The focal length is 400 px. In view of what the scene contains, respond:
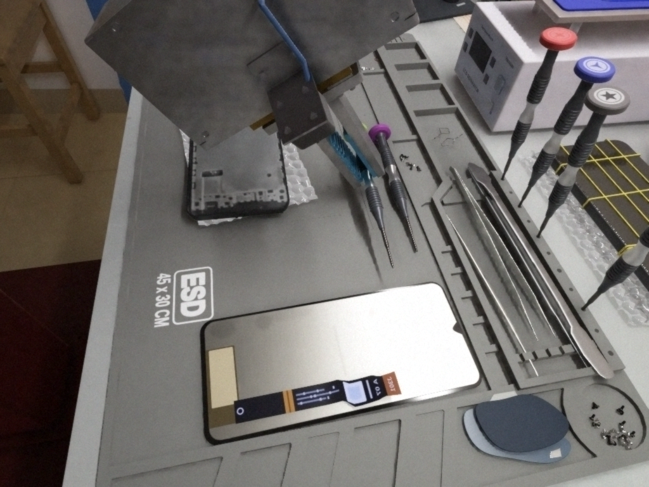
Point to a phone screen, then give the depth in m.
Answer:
[388, 369], 0.237 m

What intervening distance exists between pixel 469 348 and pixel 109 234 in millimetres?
258

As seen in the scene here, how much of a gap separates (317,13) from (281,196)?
0.136 meters

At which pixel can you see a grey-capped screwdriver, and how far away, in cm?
[609, 105], 19.6 cm

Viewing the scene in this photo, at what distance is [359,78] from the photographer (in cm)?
22.5

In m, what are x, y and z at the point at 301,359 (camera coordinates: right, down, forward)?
(-0.014, 0.068, 0.238)

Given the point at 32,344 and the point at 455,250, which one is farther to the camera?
the point at 32,344

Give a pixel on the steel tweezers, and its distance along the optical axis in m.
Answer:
(475,209), 0.305 m

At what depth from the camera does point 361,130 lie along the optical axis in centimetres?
27.2

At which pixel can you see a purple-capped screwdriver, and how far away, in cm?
[381,136], 34.4 cm

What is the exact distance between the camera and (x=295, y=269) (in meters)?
0.278

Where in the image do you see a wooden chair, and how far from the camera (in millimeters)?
(16, 18), 1137 millimeters

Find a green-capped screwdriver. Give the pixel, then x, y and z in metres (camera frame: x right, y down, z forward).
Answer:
(371, 198), at (0.033, -0.032, 0.287)

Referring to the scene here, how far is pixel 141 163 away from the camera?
1.083 feet

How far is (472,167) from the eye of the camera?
1.105 feet

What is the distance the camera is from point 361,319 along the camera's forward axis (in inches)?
10.03

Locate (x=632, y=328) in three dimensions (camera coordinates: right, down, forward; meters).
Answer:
(0.201, 0.055, 0.264)

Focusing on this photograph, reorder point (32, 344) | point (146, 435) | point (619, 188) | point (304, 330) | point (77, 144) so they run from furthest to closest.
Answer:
point (77, 144), point (32, 344), point (619, 188), point (304, 330), point (146, 435)

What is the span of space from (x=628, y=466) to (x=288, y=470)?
18.1 cm

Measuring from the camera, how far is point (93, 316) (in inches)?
9.96

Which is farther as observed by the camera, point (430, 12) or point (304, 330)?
point (430, 12)

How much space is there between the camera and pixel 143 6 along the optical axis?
0.606 ft

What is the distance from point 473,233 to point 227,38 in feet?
0.698
